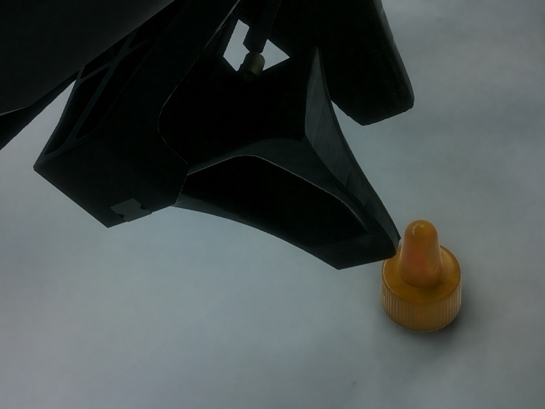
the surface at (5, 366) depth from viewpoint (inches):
10.3
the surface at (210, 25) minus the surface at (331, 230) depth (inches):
-1.9
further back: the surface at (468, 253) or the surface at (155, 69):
surface at (468, 253)
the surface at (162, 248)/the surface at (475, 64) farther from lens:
surface at (475, 64)
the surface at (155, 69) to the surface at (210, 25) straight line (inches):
0.6
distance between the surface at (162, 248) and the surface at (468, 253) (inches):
5.4
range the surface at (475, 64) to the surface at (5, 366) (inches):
11.0
